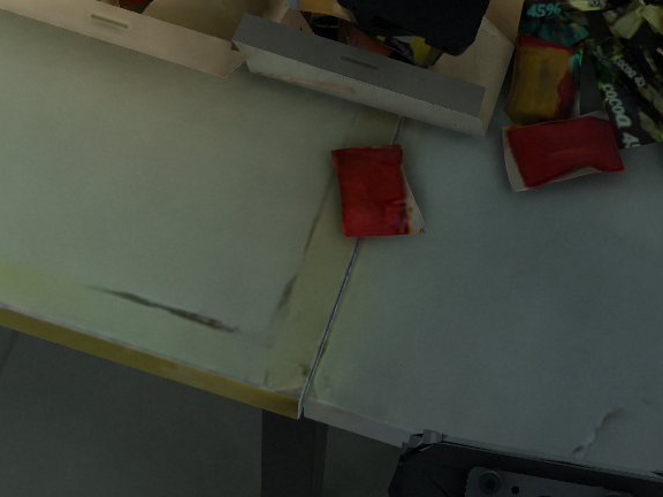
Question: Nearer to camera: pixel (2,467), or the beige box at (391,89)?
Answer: beige box at (391,89)

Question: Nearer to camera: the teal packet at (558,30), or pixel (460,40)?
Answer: pixel (460,40)

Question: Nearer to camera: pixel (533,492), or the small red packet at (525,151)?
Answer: pixel (533,492)

